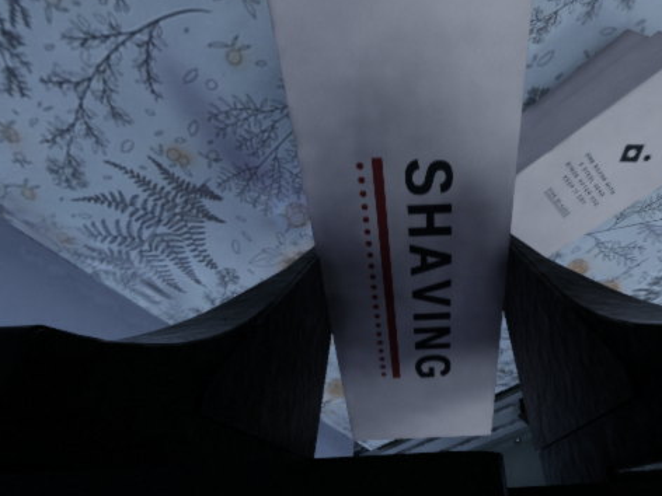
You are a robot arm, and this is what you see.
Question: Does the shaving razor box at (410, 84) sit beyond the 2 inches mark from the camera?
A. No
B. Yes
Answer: B

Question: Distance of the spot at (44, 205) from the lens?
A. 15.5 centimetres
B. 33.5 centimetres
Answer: B

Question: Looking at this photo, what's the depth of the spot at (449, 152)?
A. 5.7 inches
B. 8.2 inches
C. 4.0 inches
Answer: C

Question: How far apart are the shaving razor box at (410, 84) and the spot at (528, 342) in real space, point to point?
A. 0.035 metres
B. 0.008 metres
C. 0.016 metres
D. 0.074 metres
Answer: D

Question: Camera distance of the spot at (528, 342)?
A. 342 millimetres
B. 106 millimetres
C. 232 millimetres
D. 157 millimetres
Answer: B

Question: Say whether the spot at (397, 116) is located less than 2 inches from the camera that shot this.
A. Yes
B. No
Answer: B

